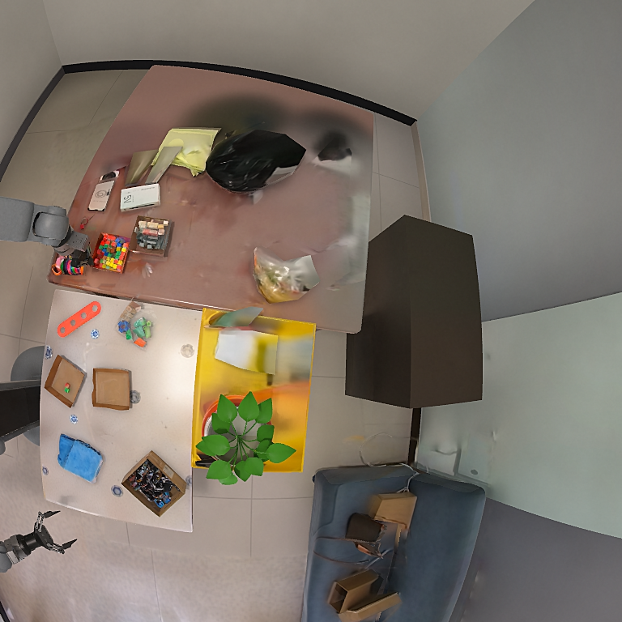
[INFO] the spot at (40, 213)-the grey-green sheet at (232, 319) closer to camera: The spot at (40, 213)
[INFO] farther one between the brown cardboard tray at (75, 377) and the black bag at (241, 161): The black bag
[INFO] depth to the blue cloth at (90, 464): 0.754 m
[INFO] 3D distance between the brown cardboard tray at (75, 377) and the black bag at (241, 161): 0.989 m
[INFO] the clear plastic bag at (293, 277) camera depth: 1.035 m
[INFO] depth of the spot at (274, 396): 0.865 m
